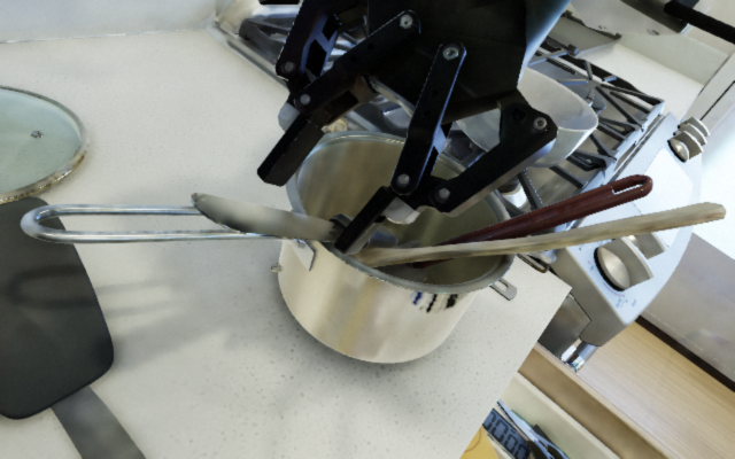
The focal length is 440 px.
The surface at column 533, row 244 — depth?
a: 6.5 inches
b: 3.8 inches
c: 2.2 inches
d: 11.2 inches
d

What's the depth of the cast iron stove grate at column 621, row 84 in this frame?
a: 40.0 inches
b: 12.8 inches
c: 70.8 inches
d: 22.6 inches
a

What is the depth value of the silver saucepan at column 340, row 301?
a: 11.2 inches
b: 32.8 inches
c: 22.9 inches
d: 16.0 inches
a

How far is the light wooden utensil at column 639, row 222 from me, looking through this camera?
a: 10.4 inches
b: 22.2 inches
a

Please compare the surface at column 446, row 177 and the surface at column 711, row 82 and say which is nearer to the camera.
a: the surface at column 446, row 177
b: the surface at column 711, row 82
a

When you look at this photo, can you tell me which of the two, the surface at column 388, row 367 or the surface at column 347, row 197, is positioned farther away from the camera that took it?
a: the surface at column 388, row 367
b: the surface at column 347, row 197
b

Is the red handled utensil at column 515, row 231 less than 30 inches out from the lens?
a: No
b: Yes
b

